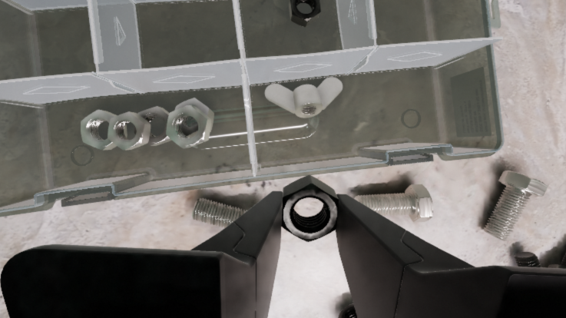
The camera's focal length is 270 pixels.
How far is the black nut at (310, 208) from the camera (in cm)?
10.0
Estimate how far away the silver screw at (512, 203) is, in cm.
19.2
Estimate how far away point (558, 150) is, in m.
0.218
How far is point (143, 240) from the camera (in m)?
0.196
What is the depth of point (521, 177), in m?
0.194
